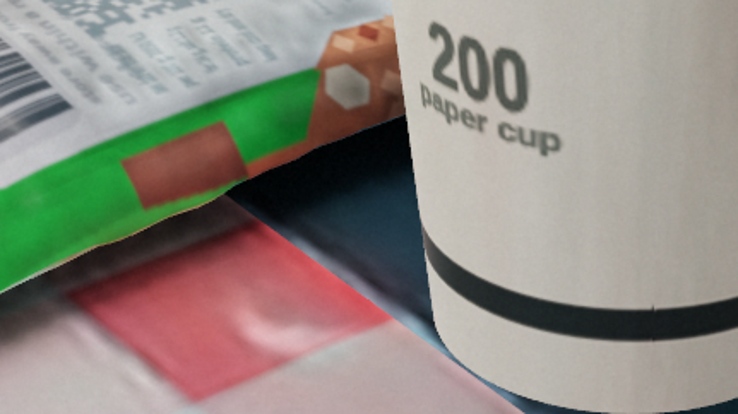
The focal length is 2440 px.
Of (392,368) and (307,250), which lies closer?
(392,368)

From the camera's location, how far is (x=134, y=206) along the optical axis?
39.3 cm

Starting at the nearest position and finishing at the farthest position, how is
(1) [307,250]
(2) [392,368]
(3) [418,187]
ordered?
(3) [418,187] < (2) [392,368] < (1) [307,250]

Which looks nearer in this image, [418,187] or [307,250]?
[418,187]

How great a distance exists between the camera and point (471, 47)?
291mm

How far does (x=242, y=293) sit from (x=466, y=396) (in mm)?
46

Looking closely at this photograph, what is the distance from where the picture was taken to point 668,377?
0.309 meters

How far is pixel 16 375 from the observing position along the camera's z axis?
0.380 metres

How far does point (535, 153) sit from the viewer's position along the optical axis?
29.4 centimetres

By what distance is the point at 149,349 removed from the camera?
15.20 inches

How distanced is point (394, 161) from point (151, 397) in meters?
0.081

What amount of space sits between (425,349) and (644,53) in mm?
113

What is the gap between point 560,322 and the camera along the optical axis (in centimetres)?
30.7

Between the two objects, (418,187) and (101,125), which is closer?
(418,187)

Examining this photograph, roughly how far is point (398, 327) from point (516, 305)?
0.272 ft

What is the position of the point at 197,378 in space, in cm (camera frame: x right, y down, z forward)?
(-2.7, 2.7, 37.9)

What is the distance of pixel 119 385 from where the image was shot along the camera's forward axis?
37.8 centimetres

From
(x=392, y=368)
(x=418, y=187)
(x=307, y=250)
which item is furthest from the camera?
(x=307, y=250)

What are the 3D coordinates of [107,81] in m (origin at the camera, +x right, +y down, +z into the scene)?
(-0.043, -0.020, 0.397)

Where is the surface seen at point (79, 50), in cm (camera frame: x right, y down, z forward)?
(-4.7, -2.6, 39.9)

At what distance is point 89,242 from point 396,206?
6.0cm

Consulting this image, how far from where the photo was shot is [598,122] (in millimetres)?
288

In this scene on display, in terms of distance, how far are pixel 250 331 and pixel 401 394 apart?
0.030 m
